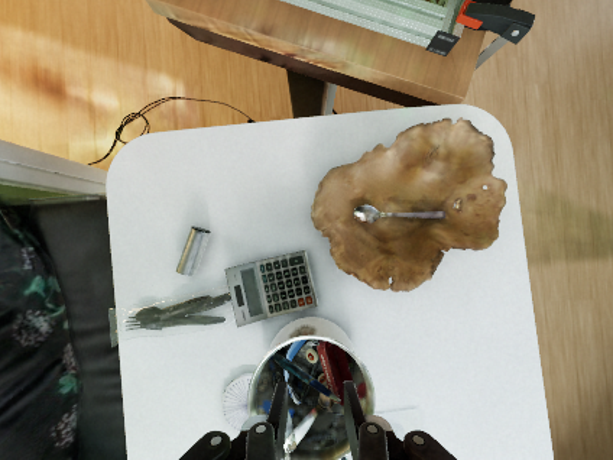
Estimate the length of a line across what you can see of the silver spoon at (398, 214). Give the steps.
True size ≈ 16.1 cm
Edge pixels: (352, 214), (444, 214)
Size in pixels = 444 − 352 = 92 px
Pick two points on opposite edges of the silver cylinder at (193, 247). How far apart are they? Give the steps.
True size ≈ 8.2 cm
Edge pixels: (184, 274), (201, 228)
Size in pixels = √((201 − 184)² + (274 − 228)²) = 49 px
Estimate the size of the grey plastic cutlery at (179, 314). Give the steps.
True size ≈ 23.2 cm
Edge pixels: (110, 329), (232, 304)
Size in pixels = √((232 − 110)² + (329 − 304)²) = 125 px
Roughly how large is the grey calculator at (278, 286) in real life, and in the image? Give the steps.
True size ≈ 14.1 cm
Edge pixels: (231, 298), (312, 278)
Size in pixels = √((312 − 231)² + (298 − 278)²) = 83 px
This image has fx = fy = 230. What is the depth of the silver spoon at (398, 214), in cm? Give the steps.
Distance = focal length × true size / size in pixels = 230 × 16.1 / 92 = 40.3 cm
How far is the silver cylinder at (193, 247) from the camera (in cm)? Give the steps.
Distance = focal length × true size / size in pixels = 230 × 8.2 / 49 = 38.5 cm
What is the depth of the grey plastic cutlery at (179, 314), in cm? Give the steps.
Distance = focal length × true size / size in pixels = 230 × 23.2 / 125 = 42.7 cm
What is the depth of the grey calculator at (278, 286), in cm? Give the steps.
Distance = focal length × true size / size in pixels = 230 × 14.1 / 83 = 39.1 cm
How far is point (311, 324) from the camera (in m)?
0.37
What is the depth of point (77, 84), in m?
1.17
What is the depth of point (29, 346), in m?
0.58
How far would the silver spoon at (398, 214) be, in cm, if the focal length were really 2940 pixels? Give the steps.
Distance = focal length × true size / size in pixels = 2940 × 16.1 / 92 = 514.5 cm
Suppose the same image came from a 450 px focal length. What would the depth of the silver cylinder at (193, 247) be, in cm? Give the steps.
Distance = focal length × true size / size in pixels = 450 × 8.2 / 49 = 75.3 cm
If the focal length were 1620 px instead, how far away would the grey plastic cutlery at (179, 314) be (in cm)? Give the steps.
Distance = focal length × true size / size in pixels = 1620 × 23.2 / 125 = 300.7 cm
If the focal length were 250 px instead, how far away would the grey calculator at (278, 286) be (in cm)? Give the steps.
Distance = focal length × true size / size in pixels = 250 × 14.1 / 83 = 42.5 cm
